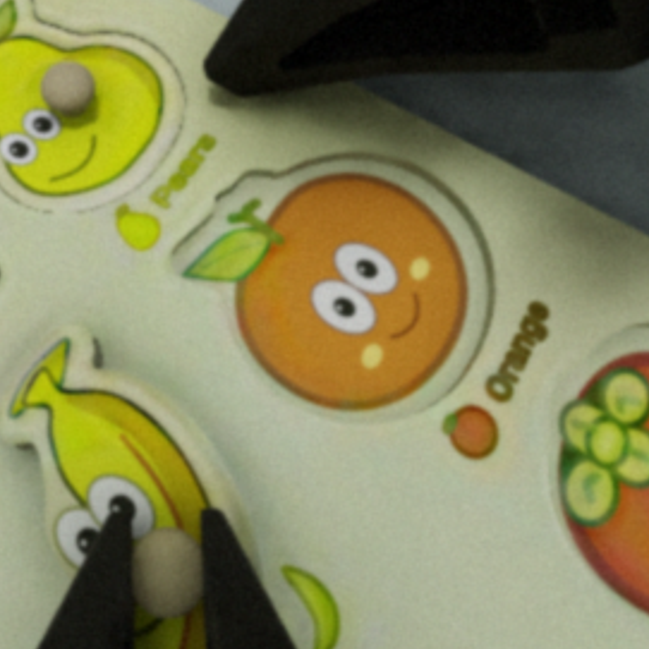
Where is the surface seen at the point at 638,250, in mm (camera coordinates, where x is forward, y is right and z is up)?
(155, 61, 18)

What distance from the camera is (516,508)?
136mm

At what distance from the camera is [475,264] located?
150 millimetres

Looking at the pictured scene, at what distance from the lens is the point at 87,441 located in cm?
11.2

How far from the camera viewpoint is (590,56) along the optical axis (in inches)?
5.00

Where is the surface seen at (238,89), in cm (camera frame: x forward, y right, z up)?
(13.9, -1.9, 5.3)

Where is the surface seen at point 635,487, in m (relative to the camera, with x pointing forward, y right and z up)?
(0.146, 0.053, -0.027)

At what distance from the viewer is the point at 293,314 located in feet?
0.46

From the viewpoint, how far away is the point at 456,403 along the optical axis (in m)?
0.14

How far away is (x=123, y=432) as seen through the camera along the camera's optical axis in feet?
0.37

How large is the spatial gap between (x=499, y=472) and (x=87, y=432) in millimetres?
75

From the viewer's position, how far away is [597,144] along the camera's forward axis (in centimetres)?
16.8

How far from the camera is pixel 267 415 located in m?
0.13
